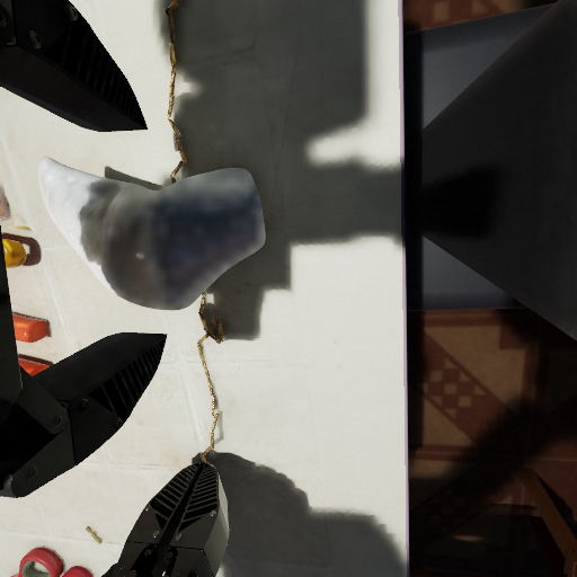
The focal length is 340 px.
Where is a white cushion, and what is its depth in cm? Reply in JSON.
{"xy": [103, 218], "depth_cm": 14.8}
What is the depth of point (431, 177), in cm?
43.2
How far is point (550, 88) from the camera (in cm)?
16.1
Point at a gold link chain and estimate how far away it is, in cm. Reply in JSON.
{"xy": [171, 87], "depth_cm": 19.1}
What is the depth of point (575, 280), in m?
0.149
